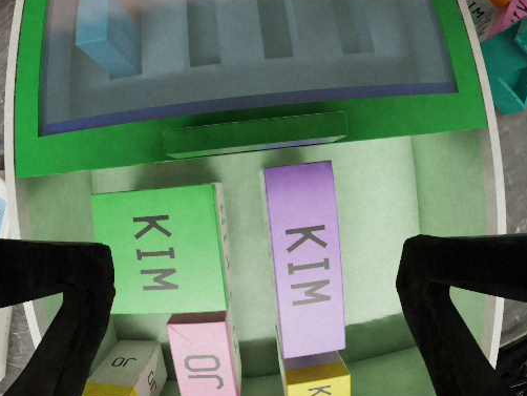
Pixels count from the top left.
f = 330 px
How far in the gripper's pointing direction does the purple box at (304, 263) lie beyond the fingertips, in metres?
0.060 m
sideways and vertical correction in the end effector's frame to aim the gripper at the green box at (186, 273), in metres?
Left: 0.031 m, then down: 0.035 m
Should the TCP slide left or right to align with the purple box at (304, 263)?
Right
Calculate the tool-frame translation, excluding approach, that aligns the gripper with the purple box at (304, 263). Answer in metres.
Right: 0.022 m, then down: 0.027 m
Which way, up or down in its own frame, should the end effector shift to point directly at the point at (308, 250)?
Down
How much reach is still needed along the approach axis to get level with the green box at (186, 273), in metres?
0.064 m
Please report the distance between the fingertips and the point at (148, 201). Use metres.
0.086 m
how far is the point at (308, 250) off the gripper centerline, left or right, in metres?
Right: 0.023 m
